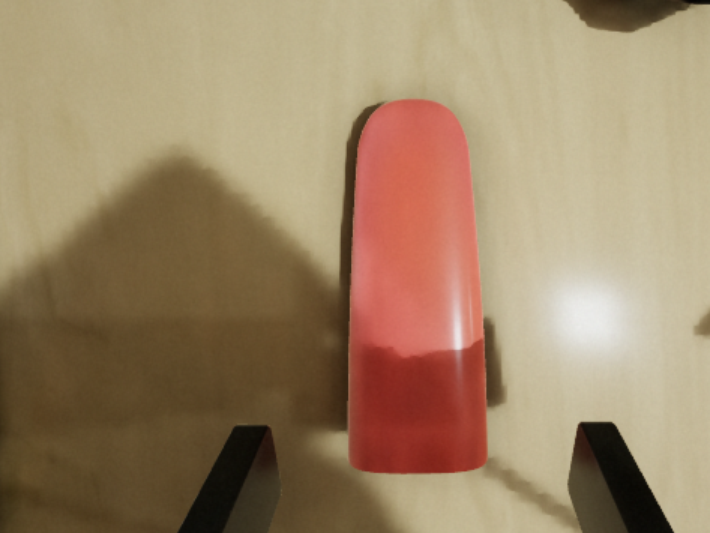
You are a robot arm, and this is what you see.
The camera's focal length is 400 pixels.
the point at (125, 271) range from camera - 15 cm
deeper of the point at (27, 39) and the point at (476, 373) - the point at (27, 39)
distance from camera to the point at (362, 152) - 12 cm
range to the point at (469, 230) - 11 cm
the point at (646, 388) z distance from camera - 12 cm
